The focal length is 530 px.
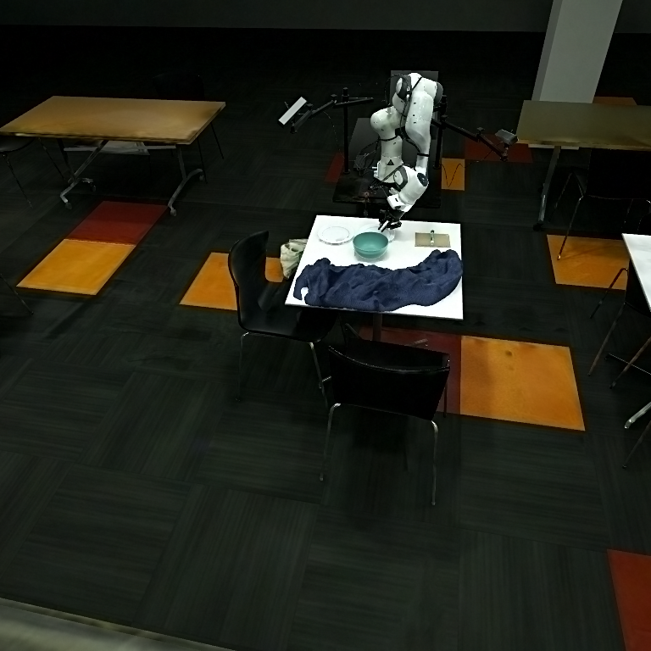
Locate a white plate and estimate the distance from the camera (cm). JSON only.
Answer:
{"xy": [332, 236], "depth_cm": 268.1}

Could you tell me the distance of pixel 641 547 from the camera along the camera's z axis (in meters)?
2.189

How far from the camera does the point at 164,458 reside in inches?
101.99

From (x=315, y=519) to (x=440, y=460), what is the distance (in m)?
0.657

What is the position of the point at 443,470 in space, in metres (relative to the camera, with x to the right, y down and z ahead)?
(0.555, 0.682, 2.486)

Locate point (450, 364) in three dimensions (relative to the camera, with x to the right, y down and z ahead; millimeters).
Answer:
(705, 222, 2986)

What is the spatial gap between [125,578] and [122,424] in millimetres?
822

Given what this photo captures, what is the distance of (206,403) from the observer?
9.321 feet

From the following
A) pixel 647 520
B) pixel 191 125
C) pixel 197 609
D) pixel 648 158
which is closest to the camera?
pixel 197 609

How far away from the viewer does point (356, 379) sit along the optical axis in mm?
2025

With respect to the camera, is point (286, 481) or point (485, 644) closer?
point (485, 644)

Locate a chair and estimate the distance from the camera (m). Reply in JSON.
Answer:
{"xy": [281, 320], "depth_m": 2.662}

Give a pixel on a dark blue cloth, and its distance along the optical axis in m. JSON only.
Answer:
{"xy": [374, 285], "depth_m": 2.282}

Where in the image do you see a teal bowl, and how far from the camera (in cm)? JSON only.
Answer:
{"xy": [364, 247], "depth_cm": 259.3}

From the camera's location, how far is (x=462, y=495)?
2389 mm

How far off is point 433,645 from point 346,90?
261.8 centimetres

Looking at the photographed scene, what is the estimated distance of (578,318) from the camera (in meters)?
3.240

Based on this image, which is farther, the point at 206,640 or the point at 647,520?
the point at 647,520

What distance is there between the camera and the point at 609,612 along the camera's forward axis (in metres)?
2.009

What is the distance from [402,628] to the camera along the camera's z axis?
199.2cm

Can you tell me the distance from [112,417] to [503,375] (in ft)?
6.946
